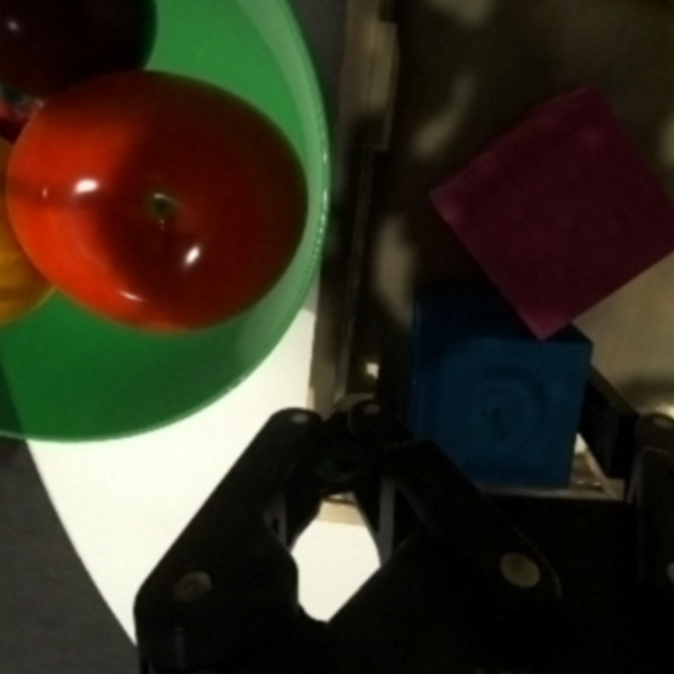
Can I get the width of the pink block near x=557, y=227?
=> The real width of the pink block near x=557, y=227 is roughly 5.4 cm.
Which object, the pink block near x=557, y=227 or the red fruit near x=166, y=156, has more distance to the camera?
=> Given the pink block near x=557, y=227 and the red fruit near x=166, y=156, the farther one from the lens is the pink block.
